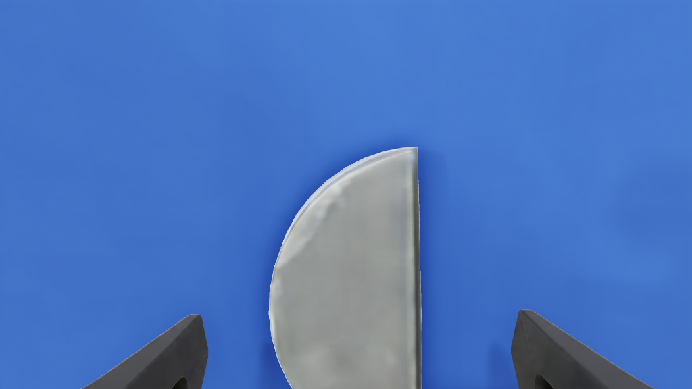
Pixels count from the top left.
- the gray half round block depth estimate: 6 inches
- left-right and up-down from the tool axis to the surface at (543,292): right by 3 inches, down by 1 inch
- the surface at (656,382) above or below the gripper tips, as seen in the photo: below
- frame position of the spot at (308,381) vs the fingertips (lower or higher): lower
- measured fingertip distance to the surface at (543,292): 3 inches
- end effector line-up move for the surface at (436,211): right by 1 inch, up by 0 inches
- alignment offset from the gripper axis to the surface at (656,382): right by 5 inches, down by 2 inches
